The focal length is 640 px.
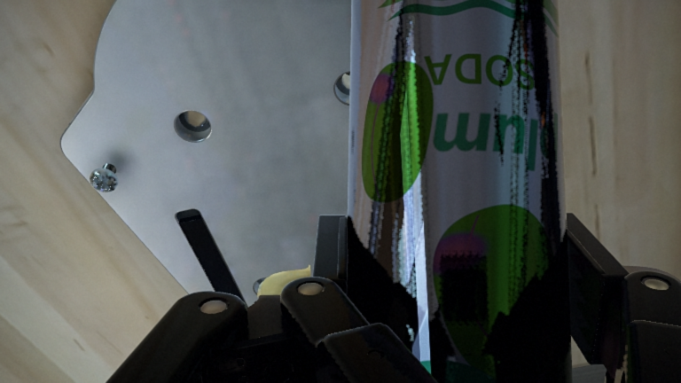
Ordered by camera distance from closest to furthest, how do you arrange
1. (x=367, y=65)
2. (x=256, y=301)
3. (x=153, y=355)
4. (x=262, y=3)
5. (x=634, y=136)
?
(x=153, y=355)
(x=256, y=301)
(x=367, y=65)
(x=262, y=3)
(x=634, y=136)

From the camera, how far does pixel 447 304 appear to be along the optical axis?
0.426 ft

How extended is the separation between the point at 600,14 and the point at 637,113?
0.060 metres

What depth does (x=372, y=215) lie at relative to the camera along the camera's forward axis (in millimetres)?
142

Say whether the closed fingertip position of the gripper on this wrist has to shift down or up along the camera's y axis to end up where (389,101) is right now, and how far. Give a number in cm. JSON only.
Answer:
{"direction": "up", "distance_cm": 3.4}

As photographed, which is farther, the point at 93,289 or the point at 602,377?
the point at 602,377

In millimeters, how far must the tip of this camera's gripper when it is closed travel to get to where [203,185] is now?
144

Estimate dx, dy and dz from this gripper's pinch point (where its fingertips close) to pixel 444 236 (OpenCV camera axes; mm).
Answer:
(-6, -4, -41)

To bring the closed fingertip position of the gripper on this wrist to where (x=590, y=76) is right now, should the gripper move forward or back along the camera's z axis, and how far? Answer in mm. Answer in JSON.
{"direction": "forward", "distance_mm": 114}

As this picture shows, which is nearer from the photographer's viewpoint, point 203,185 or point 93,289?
point 203,185

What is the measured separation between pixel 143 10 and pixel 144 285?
0.189m

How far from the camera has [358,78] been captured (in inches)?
6.07

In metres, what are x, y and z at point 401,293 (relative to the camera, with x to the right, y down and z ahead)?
(0.013, 0.022, 0.134)

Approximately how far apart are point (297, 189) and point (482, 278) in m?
0.165

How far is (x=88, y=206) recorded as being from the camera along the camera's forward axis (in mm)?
332

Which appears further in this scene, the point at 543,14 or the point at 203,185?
the point at 203,185

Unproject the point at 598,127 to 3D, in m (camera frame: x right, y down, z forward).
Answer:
(0.124, -0.031, 0.307)

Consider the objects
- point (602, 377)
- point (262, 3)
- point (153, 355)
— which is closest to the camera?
point (153, 355)

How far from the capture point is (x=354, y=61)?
0.519 feet

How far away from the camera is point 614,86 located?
291 mm

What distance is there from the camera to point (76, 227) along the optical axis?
342mm

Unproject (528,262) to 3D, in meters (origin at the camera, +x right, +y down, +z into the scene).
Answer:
(0.039, 0.015, 0.133)

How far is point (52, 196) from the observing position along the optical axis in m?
0.327

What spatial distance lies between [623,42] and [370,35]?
0.568 feet

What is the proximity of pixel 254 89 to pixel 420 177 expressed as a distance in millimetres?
137

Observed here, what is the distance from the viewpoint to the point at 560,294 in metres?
0.139

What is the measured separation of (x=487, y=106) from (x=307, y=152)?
0.480ft
